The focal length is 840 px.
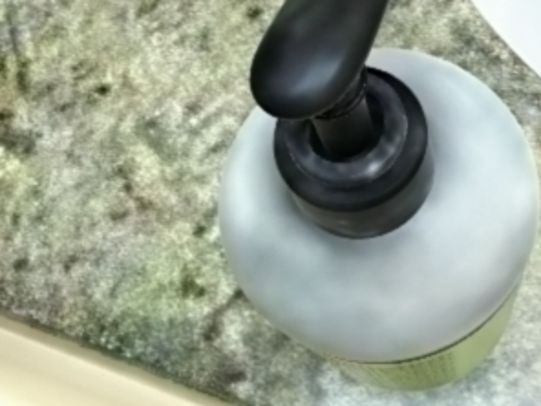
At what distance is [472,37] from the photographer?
0.302m

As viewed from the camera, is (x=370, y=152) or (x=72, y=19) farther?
(x=72, y=19)

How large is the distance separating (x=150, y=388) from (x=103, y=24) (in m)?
0.222

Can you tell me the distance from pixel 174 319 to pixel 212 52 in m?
0.104

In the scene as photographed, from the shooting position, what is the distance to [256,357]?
0.286 meters

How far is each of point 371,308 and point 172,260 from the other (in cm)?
15.5

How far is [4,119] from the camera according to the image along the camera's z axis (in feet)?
1.107

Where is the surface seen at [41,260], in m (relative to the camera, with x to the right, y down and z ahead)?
(-0.088, 0.022, 0.316)

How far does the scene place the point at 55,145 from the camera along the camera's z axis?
0.329 m

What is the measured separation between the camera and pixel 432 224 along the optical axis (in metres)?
0.155

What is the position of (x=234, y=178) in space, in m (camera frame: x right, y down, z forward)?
(-0.007, -0.005, 0.173)

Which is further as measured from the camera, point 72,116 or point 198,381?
point 72,116

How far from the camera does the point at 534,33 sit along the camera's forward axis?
0.439 meters

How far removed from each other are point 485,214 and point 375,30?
0.061 meters

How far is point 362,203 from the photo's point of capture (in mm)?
140

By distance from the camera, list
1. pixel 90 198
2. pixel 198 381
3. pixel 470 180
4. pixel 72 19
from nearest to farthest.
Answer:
pixel 470 180 < pixel 198 381 < pixel 90 198 < pixel 72 19

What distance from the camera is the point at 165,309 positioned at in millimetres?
299
